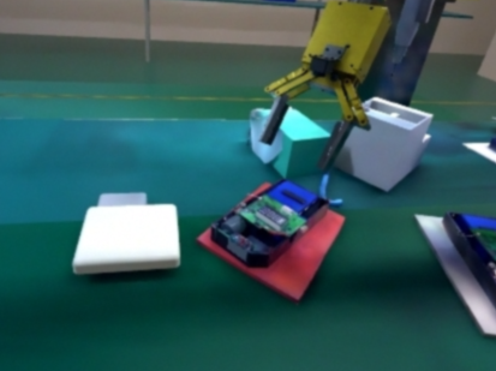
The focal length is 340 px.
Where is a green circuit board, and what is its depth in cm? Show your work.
Location: (278, 216)
Endpoints: (251, 204), (296, 231)
Size in pixels = sqrt((296 - 251)**2 + (231 - 204)**2) = 52 px
Physical size ~ 8.2 cm
Depth = focal length * physical size / size in pixels = 340 * 8.2 / 52 = 53.6 cm
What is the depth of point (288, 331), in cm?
41.5
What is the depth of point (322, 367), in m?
0.381
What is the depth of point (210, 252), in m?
0.519
